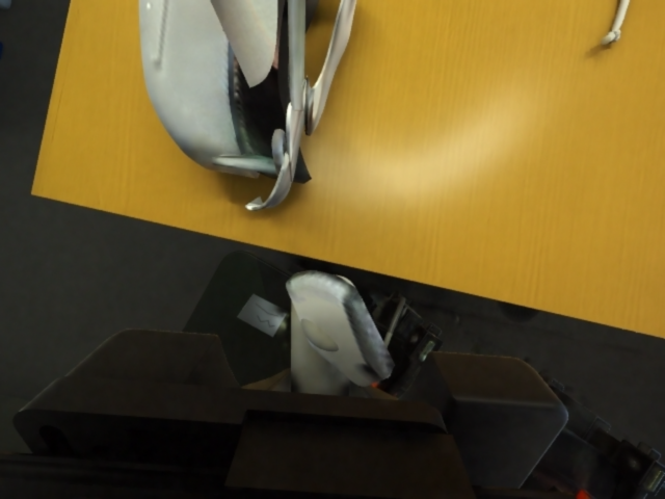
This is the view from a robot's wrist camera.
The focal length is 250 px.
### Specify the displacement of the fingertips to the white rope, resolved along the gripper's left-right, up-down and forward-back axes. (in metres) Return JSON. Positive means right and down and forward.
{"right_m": 0.268, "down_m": -0.217, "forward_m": 0.203}

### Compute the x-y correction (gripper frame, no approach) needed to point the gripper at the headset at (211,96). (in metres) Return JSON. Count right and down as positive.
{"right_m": -0.065, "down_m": -0.150}

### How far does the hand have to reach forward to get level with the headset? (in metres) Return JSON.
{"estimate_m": 0.067}

